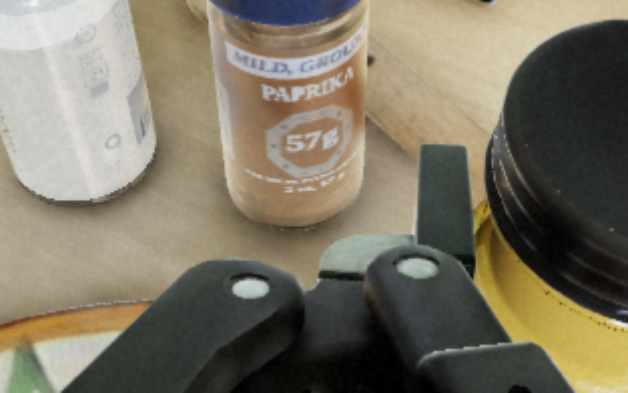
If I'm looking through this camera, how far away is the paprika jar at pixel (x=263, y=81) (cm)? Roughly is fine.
30 centimeters, roughly.
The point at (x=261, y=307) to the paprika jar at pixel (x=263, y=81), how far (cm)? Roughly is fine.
It comes to 19 centimeters.
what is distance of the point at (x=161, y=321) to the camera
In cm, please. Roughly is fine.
I'd estimate 11 centimeters.
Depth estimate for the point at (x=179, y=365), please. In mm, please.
Roughly 106 millimeters from the viewpoint.
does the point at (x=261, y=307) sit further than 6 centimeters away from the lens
yes
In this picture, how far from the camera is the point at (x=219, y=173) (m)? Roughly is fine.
About 0.37 meters.
